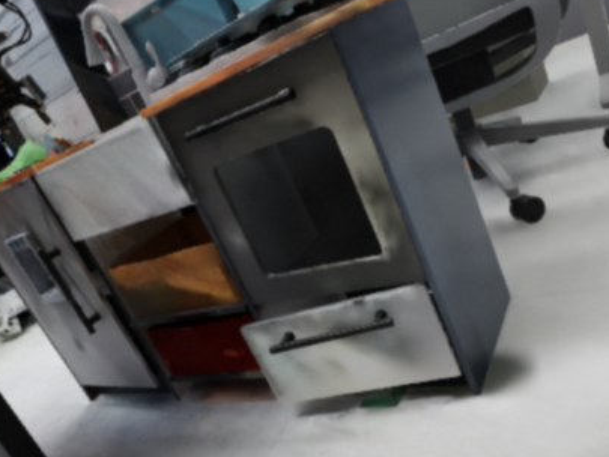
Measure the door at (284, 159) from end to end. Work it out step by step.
Physical size ≈ 35.0 cm
Opposite edges: (243, 73), (347, 291)
Size in the image = √((347 − 243)² + (291 − 73)²) = 242 px
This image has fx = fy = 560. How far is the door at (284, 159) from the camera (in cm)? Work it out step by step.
Depth = focal length × physical size / size in the image = 560 × 35.0 / 242 = 81.0 cm
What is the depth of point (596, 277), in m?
0.977
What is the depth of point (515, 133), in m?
1.479
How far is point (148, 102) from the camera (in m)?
1.089
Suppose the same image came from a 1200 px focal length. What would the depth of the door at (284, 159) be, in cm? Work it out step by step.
Depth = focal length × physical size / size in the image = 1200 × 35.0 / 242 = 173.6 cm
